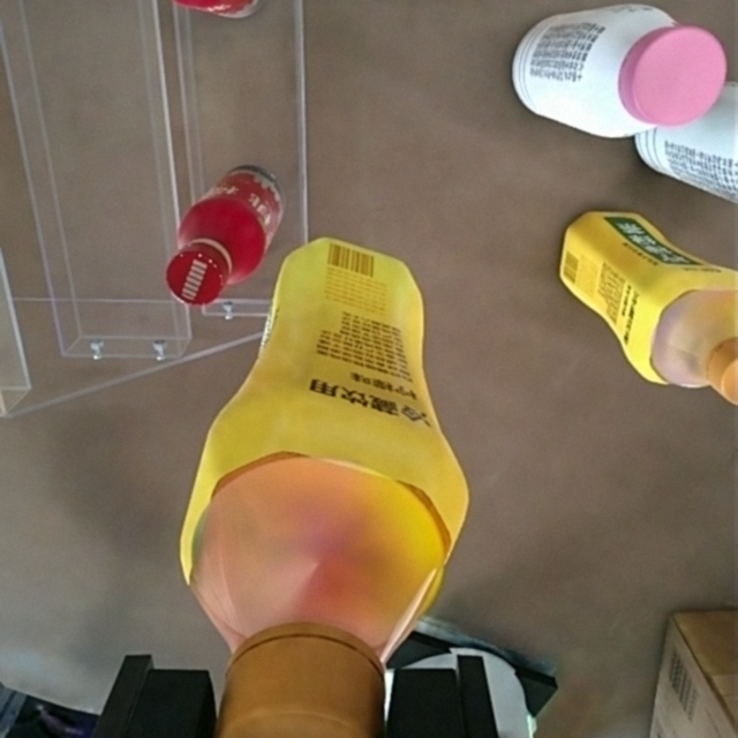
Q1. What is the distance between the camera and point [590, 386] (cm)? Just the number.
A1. 56.0

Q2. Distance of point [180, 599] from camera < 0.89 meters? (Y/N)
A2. Y

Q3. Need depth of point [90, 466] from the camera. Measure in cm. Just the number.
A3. 58.8

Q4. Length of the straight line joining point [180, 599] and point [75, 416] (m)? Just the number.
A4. 0.211

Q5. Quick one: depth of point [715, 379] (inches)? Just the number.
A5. 12.5

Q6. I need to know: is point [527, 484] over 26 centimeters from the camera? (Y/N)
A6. Y

